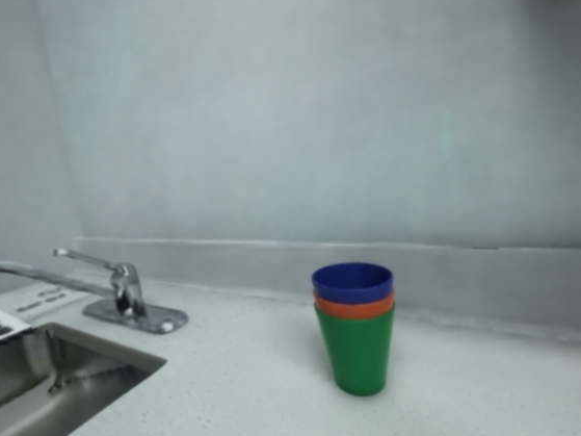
Is the blue cup @ 344,277 farther from the camera than the orange cup @ 370,313, or is it the other way around?
Answer:
the blue cup
How far are the orange cup @ 370,313 and the white flat rectangle @ 42,306 from each other?
Answer:
69.2 centimeters
how far away is the white flat rectangle @ 42,306 from the camera in this shot
Answer:
59.6 centimeters
I'm wondering how far the surface at 79,393 is from the blue cup @ 344,277.
Answer:
54.1 centimeters
Please compute the straight-line distance between the surface at 212,324 and the surface at 350,127.
Answer:
37.1 centimeters
